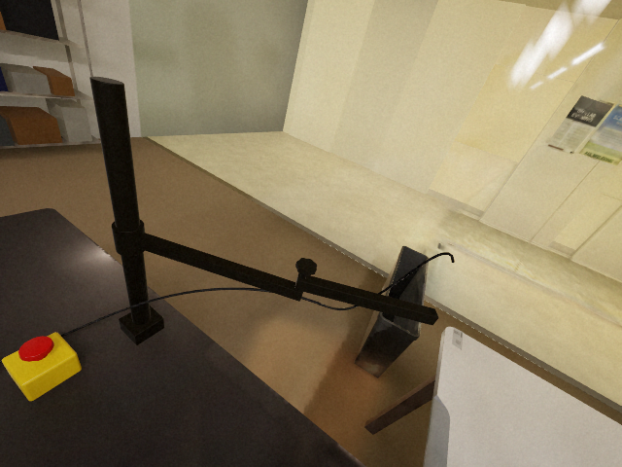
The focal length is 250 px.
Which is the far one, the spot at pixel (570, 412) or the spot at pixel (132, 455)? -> The spot at pixel (570, 412).
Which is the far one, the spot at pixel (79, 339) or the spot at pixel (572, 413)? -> The spot at pixel (572, 413).
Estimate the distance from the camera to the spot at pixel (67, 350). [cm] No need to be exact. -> 44 cm.
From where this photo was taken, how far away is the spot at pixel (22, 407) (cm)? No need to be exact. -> 40 cm.
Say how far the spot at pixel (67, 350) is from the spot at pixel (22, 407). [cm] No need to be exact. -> 9 cm.
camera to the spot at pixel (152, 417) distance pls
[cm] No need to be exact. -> 43 cm.
